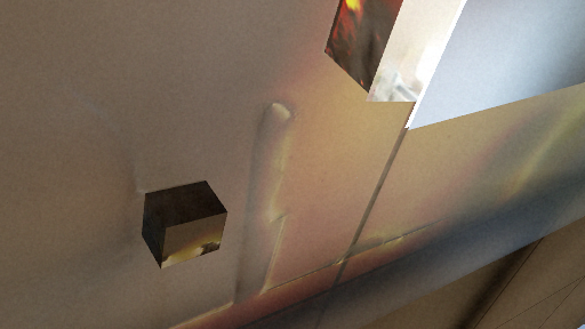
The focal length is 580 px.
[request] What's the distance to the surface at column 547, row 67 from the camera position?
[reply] The range from the camera to the surface at column 547, row 67 is 33.9 cm.
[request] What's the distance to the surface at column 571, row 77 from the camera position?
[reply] The range from the camera to the surface at column 571, row 77 is 36.7 cm.
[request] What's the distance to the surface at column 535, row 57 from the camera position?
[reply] The range from the camera to the surface at column 535, row 57 is 32.1 cm.
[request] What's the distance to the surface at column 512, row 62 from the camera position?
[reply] The range from the camera to the surface at column 512, row 62 is 31.0 cm.
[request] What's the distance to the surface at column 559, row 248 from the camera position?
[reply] The range from the camera to the surface at column 559, row 248 is 102.4 cm.
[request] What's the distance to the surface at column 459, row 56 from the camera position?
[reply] The range from the camera to the surface at column 459, row 56 is 27.7 cm.
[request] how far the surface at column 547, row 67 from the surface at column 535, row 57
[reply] The estimated distance from the surface at column 535, row 57 to the surface at column 547, row 67 is 2.3 cm.
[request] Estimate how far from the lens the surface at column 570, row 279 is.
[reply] The surface at column 570, row 279 is at a depth of 129.6 cm.
